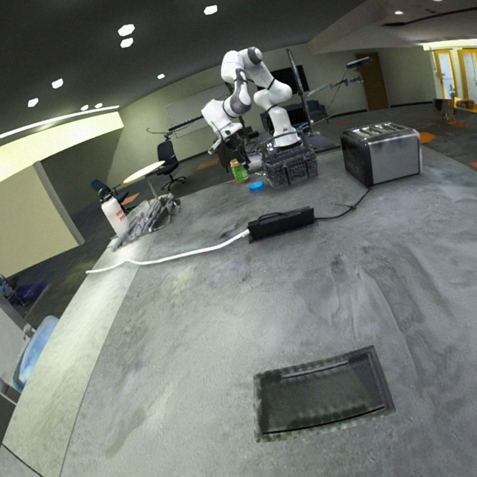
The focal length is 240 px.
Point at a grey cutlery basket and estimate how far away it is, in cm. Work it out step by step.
Position in the image: (273, 170)
Edges: (278, 134), (296, 183)
Size in the image = sqrt((296 - 278)**2 + (183 - 134)**2) = 52 px
Real size ~ 22.8 cm
Depth = focal length * real size / size in the image = 240 * 22.8 / 52 = 105.2 cm
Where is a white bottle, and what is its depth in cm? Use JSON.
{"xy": [109, 211], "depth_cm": 110.2}
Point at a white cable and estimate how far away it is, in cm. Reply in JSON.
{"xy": [242, 235], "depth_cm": 75.5}
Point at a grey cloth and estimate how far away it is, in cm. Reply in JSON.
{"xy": [159, 209], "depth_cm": 117.3}
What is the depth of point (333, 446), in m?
0.243
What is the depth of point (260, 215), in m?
0.895
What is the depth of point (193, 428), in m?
0.330
